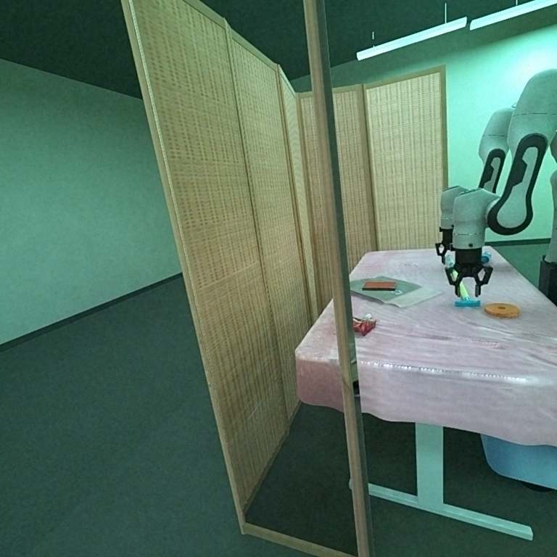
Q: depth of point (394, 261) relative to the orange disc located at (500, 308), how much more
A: 0.774 metres.
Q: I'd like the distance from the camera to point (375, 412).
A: 0.791 metres.
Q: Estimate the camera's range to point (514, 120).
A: 0.828 metres.
